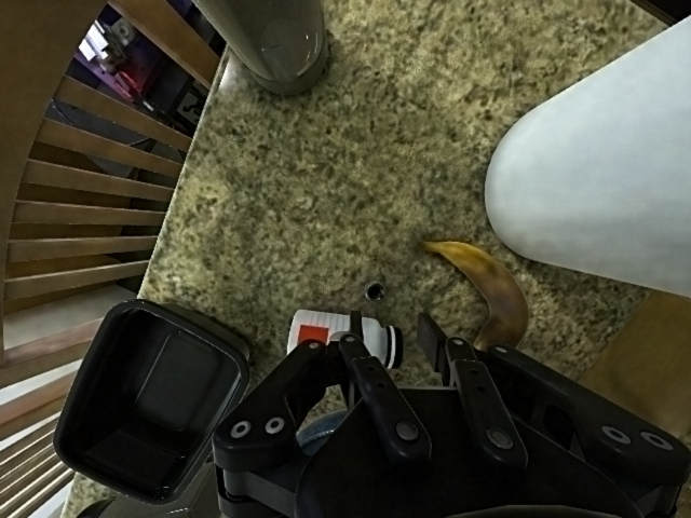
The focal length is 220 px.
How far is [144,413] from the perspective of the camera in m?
0.271

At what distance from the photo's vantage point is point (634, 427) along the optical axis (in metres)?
0.068

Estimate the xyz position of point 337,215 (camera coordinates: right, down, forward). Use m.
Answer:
(-0.008, -0.044, 0.228)

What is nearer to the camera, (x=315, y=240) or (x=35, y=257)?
(x=315, y=240)

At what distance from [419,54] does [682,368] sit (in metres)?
0.579

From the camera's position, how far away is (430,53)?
0.658 ft

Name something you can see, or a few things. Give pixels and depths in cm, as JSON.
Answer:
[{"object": "black rectangular tray", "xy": [164, 413], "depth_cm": 27.0}, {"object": "wooden chair", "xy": [5, 481], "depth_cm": 36.0}, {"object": "overripe banana", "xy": [490, 280], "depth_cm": 20.7}]

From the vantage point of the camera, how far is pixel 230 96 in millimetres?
210

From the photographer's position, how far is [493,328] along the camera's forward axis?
0.737 ft

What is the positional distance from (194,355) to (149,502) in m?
0.163

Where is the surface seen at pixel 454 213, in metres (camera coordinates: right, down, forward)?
(0.109, -0.046, 0.225)

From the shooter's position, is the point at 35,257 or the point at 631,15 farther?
the point at 35,257

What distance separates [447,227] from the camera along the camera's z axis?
0.228 meters

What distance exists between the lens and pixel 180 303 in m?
0.249

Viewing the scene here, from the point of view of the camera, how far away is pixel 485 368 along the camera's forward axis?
89mm

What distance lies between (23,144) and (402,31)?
0.360m

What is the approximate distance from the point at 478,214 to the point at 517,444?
0.210 m

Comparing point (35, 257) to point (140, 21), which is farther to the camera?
point (35, 257)
